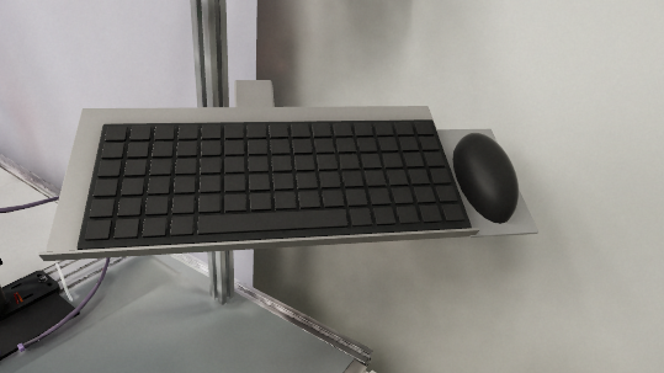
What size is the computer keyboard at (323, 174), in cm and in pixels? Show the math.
True size ~ 34.7 cm
Edge pixels: (90, 187), (449, 167)
Size in pixels = sqrt((449 - 90)**2 + (187 - 167)**2) = 360 px
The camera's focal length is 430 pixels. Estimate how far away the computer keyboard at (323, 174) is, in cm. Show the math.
Distance = focal length * true size / size in pixels = 430 * 34.7 / 360 = 41.4 cm
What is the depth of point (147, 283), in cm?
74.9
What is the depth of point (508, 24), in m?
0.478
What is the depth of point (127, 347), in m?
0.634
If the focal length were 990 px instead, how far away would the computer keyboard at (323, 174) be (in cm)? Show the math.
Distance = focal length * true size / size in pixels = 990 * 34.7 / 360 = 95.4 cm
